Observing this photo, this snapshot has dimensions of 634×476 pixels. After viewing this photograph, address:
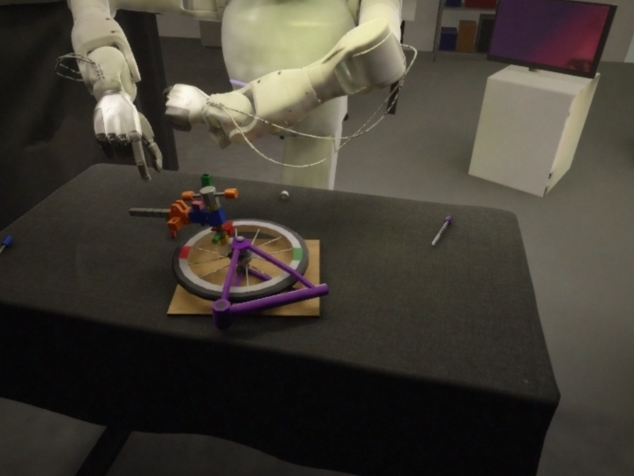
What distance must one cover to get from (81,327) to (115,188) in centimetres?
51.5

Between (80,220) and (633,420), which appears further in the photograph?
(633,420)

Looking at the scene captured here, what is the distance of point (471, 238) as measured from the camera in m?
1.177

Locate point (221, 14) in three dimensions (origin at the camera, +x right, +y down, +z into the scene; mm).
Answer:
(-235, -550, 1236)

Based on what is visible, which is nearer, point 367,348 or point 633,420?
point 367,348

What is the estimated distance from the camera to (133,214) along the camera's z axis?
1056 mm

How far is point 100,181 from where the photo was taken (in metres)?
1.384

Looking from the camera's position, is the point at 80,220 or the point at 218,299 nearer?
the point at 218,299

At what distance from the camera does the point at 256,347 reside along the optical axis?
0.879 m

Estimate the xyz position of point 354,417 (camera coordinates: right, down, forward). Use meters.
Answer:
(0.067, 0.326, 0.908)

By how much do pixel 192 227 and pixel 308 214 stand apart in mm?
283

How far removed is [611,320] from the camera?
2.036 m

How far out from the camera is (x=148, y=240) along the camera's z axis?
1150 mm

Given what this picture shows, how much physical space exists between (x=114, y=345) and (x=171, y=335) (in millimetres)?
136

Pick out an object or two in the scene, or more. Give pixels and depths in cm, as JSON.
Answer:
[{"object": "bicycle wheel", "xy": [227, 269], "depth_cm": 104.9}, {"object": "slider", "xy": [178, 217], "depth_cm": 99.5}]

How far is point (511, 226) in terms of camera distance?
121.7cm

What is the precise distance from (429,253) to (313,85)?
44.5 centimetres

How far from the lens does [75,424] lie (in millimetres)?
1600
